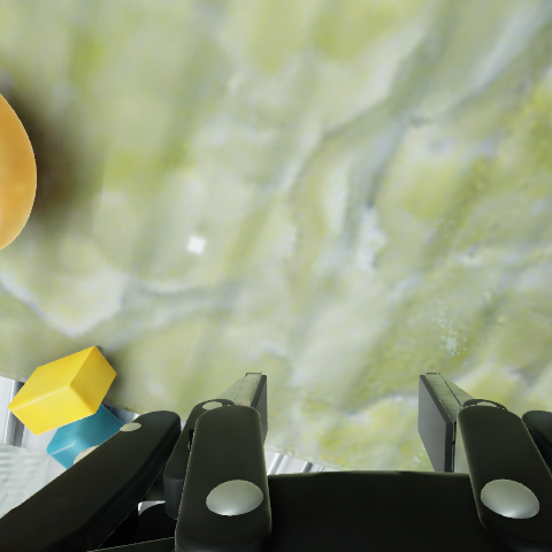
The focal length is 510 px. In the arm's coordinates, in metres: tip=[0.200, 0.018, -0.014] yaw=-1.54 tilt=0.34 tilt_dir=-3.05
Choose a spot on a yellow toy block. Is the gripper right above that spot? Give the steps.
Yellow toy block: at (70, 382)
Going straight down, the gripper lands at: (332, 271)
Error right in the picture ≈ -0.115 m
Error up in the picture ≈ -0.039 m
Picture right, in the arm's axes = (cos(yaw), sin(yaw)) = (cos(-1.54), sin(-1.54)) = (0.031, -1.000)
Picture up, in the arm's axes = (-sin(yaw), cos(yaw)) = (1.000, 0.031)
Move = error right * picture right + error up * picture up = -0.115 * (0.031, -1.000) + (-0.039) * (1.000, 0.031) = (-0.043, 0.114) m
Goal = tip + move = (0.200, 0.018) + (-0.043, 0.114) = (0.157, 0.132) m
Distance to move = sqrt((-0.043)^2 + 0.114^2) = 0.122 m
Lined up (within 0.02 m)? 0.122 >= 0.02, so no
